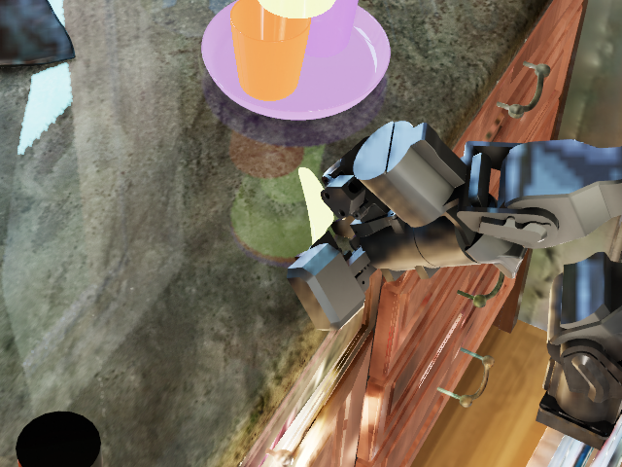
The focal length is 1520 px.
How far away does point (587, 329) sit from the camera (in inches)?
47.18

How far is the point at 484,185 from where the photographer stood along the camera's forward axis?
1141 mm

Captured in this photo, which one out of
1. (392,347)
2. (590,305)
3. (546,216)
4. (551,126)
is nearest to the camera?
(546,216)

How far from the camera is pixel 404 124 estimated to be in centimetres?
114.2

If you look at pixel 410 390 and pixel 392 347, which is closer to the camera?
pixel 392 347

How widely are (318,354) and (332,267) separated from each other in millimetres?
194

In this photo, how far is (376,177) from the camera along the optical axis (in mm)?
1120

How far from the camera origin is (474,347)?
222.8cm

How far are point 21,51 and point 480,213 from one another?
58.8cm

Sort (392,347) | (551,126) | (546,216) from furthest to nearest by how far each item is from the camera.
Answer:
(551,126)
(392,347)
(546,216)

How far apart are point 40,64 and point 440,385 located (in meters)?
0.834

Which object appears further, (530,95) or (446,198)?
(530,95)

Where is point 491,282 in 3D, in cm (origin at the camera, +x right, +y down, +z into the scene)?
(25.4, 6.9, 214.2)

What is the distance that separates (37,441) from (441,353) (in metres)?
1.337

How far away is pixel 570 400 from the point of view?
1.286 meters

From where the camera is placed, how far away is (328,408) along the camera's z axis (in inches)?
59.21

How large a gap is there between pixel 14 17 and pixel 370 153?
548mm

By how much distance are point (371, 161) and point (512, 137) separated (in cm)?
74.7

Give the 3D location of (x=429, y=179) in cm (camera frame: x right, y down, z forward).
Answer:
(8.8, -4.0, 112.8)

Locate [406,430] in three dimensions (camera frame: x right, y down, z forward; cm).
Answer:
(12.5, 25.6, 198.1)

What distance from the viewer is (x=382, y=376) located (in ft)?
5.604

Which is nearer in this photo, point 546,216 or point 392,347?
point 546,216

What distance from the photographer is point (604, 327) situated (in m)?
1.194
